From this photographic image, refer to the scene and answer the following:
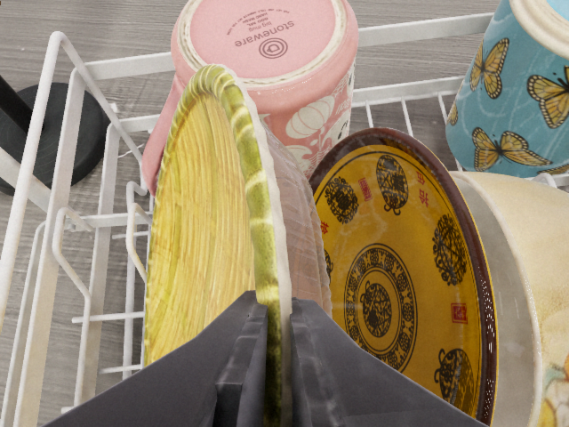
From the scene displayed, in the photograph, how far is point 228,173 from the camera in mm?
151

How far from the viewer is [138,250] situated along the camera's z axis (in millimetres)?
331

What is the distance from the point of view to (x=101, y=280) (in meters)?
0.272

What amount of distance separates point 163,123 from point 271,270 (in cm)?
15.5

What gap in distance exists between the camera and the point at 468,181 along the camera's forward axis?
0.536 ft

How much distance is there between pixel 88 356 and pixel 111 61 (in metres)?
0.173

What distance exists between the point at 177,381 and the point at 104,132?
36.0 cm

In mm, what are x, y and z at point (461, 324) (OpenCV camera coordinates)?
(55, 34, 136)

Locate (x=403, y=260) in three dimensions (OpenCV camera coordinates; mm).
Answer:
(46, 18, 169)

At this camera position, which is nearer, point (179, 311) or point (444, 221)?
point (444, 221)

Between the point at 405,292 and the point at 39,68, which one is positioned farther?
the point at 39,68

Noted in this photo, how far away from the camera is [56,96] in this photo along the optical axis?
1.237 ft

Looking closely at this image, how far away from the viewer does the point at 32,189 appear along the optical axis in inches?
8.71

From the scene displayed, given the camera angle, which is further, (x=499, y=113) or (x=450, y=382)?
(x=499, y=113)

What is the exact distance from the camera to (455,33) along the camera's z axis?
0.895ft

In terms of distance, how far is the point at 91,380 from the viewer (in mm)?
246

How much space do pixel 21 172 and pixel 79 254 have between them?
0.500 ft
